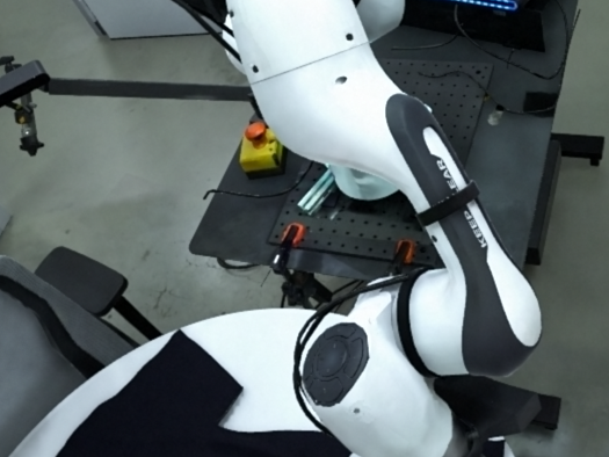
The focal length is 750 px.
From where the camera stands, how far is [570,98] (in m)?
2.301

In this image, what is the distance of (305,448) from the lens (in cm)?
114.6

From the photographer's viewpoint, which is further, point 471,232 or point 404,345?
point 404,345

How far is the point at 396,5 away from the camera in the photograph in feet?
3.235

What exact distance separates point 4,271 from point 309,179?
0.515 metres

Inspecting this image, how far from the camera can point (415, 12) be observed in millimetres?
1508

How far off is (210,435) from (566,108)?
1604 millimetres

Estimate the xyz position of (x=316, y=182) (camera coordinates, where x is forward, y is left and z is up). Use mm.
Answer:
(1378, -23, 85)

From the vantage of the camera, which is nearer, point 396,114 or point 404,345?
point 396,114

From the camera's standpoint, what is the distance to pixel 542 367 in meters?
1.852

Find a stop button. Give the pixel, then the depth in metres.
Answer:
(265,164), 1.408 metres

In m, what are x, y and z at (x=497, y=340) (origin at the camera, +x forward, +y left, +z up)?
(0.608, -0.158, -0.092)

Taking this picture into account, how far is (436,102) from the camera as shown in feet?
4.571

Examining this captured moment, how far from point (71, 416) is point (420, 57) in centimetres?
91.0

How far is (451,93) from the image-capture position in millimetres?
1394

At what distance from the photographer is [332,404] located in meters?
0.611

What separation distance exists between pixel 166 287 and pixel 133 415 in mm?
1135
